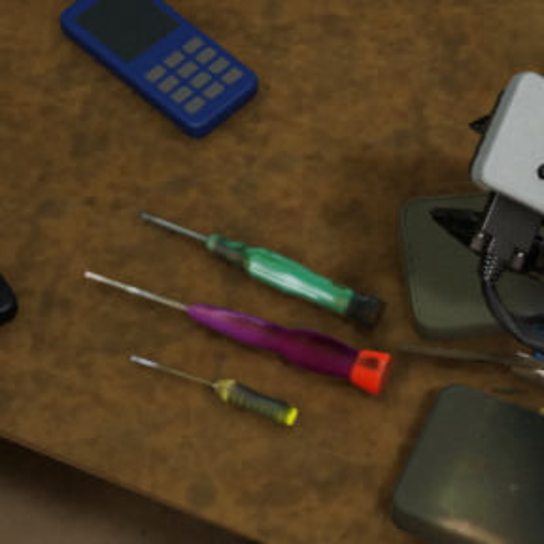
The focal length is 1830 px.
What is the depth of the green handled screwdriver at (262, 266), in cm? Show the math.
Real size ≈ 14.1 cm
Edge pixels: (137, 212), (381, 317)
Size in the image = √((381 - 137)² + (317 - 212)²) = 266 px
Depth = focal length · real size / size in the image = 1830 · 14.1 / 266 = 97.0 cm
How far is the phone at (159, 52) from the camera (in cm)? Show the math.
Real size ≈ 5.1 cm
Edge pixels: (130, 90), (186, 19)
Size in the image = √((186 - 130)² + (90 - 19)²) = 90 px
Depth = focal length · real size / size in the image = 1830 · 5.1 / 90 = 103.7 cm
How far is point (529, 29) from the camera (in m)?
1.020
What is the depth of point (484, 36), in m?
1.016
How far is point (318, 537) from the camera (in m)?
0.851
